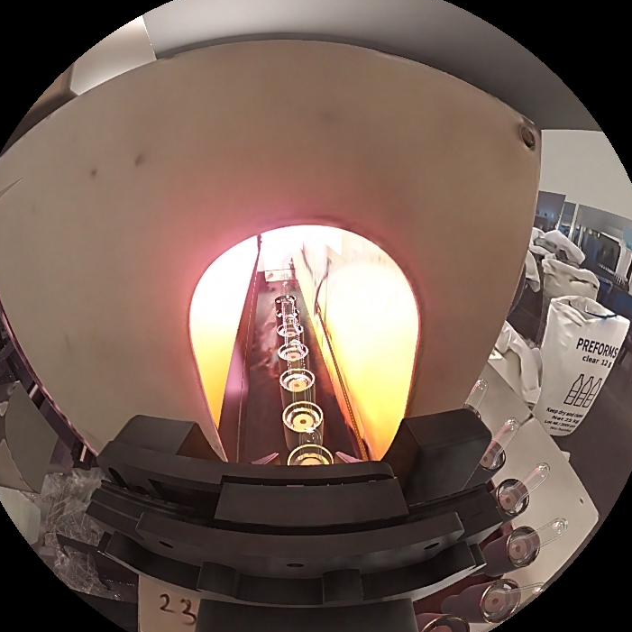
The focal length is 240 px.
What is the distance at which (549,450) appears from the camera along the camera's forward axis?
0.620 feet

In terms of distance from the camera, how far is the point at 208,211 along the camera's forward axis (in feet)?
0.205

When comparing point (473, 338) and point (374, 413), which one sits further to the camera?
point (374, 413)

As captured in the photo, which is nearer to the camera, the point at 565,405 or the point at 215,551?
the point at 215,551

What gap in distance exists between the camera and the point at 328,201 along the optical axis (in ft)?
0.218

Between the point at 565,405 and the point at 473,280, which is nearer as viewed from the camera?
the point at 473,280

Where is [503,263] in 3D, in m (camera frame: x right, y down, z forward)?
(0.084, -0.024, 0.085)

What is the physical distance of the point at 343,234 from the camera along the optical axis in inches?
9.63

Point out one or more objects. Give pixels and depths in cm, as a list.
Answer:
- preform (511, 504): 11.1 cm

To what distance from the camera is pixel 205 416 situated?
10.3cm

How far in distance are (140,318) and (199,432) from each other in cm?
5.5

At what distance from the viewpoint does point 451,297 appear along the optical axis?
89 mm

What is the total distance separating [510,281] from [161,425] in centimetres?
14.2

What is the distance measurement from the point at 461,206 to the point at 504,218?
26 mm

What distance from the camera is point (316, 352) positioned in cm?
48.7

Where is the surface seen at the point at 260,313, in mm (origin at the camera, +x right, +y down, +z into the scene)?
(-152, -8, 651)

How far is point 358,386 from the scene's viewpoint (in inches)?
9.02

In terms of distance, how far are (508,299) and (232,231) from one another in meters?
0.125
